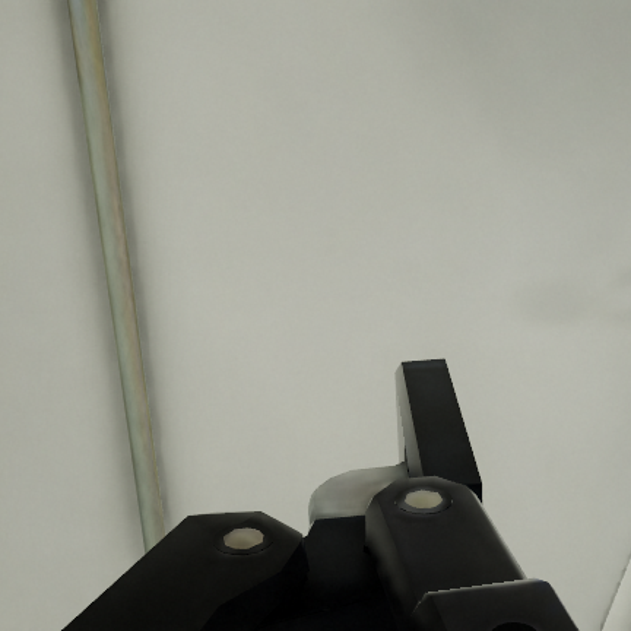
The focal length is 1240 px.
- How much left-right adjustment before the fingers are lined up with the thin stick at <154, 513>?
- 0.06 metres to the left or so.
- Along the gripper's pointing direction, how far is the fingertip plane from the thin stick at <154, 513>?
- Estimated 0.07 metres.
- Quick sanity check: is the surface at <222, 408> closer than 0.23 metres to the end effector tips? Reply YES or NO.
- YES
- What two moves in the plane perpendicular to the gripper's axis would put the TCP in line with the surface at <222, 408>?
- It's 0.05 metres to the left and 0.03 metres down.
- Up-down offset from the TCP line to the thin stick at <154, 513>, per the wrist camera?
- That's 0.05 metres down, gripper frame.
